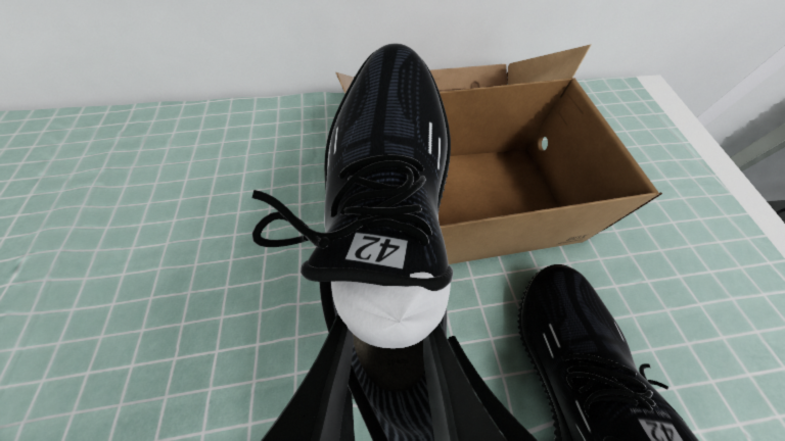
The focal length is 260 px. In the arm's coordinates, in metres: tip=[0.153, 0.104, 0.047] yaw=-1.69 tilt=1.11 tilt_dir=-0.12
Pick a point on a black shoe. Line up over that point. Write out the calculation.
Black shoe: pixel (407, 167)
Going straight down, the gripper lands at: (388, 331)
Offset right in the image ≈ 0.010 m
Offset up in the image ≈ 0.079 m
Image right, in the arm's axes = (cos(yaw), sin(yaw)) = (cos(-1.69), sin(-1.69)) = (-0.119, -0.993)
Image up, in the arm's axes = (-sin(yaw), cos(yaw)) = (0.993, -0.119)
Move = offset right × image right + offset up × image up = 0.010 × (-0.119, -0.993) + 0.079 × (0.993, -0.119) = (0.077, -0.019) m
Goal = tip + move = (0.153, 0.104) + (0.077, -0.019) = (0.230, 0.085) m
Distance to move = √(0.077² + (-0.019)²) = 0.079 m
Lined up before the move (within 0.02 m)? 0.079 ≥ 0.02, so no
